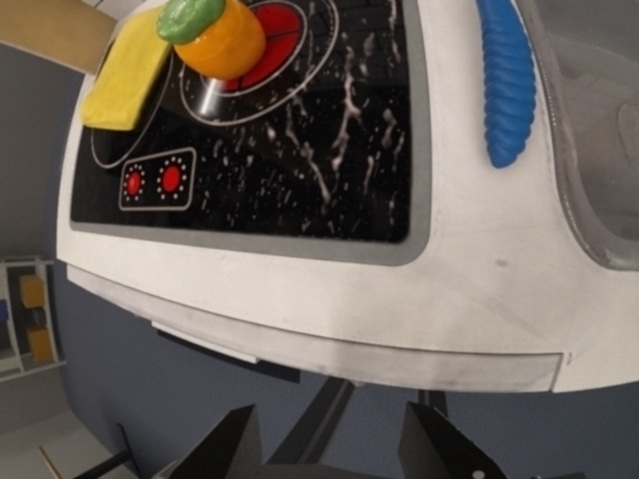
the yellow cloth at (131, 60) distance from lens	14.4 cm
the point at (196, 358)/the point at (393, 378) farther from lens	The point at (196, 358)
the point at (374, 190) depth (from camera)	9.6 cm
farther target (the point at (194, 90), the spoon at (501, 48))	The point at (194, 90)
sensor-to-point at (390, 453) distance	84.7 cm
